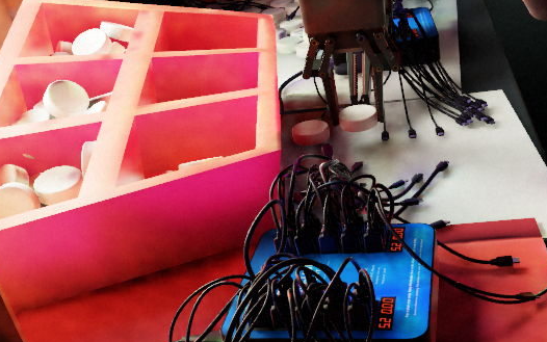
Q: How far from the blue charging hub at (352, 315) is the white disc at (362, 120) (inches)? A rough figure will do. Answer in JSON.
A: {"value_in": 16}
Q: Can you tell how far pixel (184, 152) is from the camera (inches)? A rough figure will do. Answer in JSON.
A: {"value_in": 32}
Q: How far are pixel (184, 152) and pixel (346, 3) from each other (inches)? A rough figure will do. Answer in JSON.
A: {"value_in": 10}
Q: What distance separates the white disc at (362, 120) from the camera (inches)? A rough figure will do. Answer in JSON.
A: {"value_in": 35}
